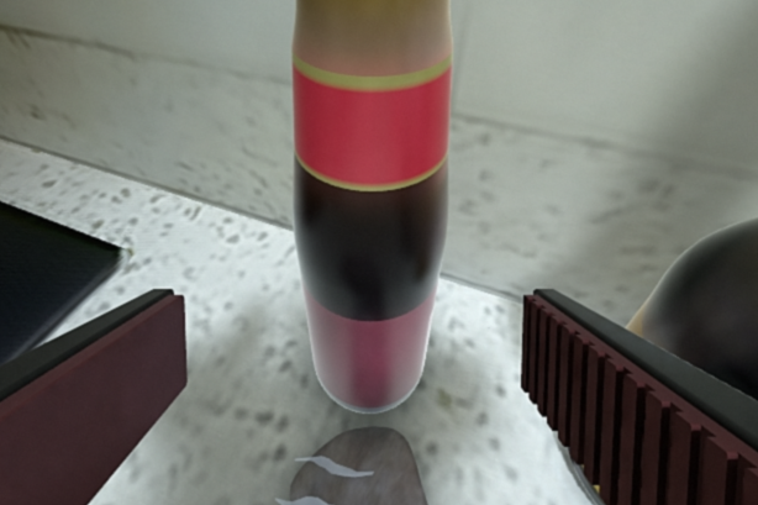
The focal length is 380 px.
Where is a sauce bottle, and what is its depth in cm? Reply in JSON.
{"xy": [351, 66], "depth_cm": 7.0}
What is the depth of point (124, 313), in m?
0.071
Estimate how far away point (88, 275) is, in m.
0.223
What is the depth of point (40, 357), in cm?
5.4
